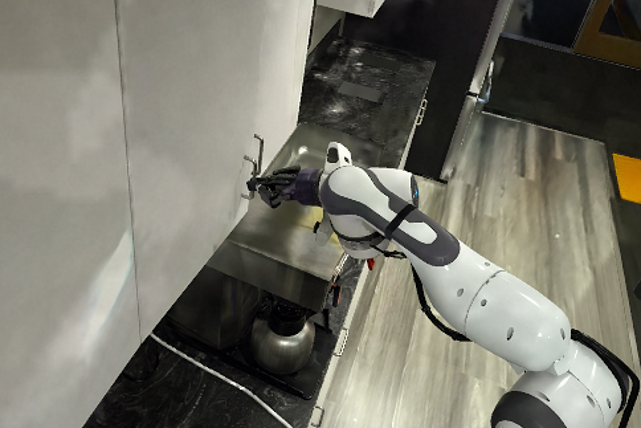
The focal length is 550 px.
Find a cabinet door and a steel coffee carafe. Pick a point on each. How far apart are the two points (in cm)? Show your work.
Cabinet door: pixel (180, 13), depth ≈ 72.6 cm
Steel coffee carafe: pixel (289, 342), depth ≈ 137.6 cm
Offset in the image plane ≈ 66.6 cm
Depth offset = 137.6 - 72.6 = 65.0 cm
Distance = √(offset in the image plane² + depth offset²) = √(66.6² + 65.0²) = 93.1 cm
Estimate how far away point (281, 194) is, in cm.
108.0
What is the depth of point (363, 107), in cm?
263.1
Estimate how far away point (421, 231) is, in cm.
80.1
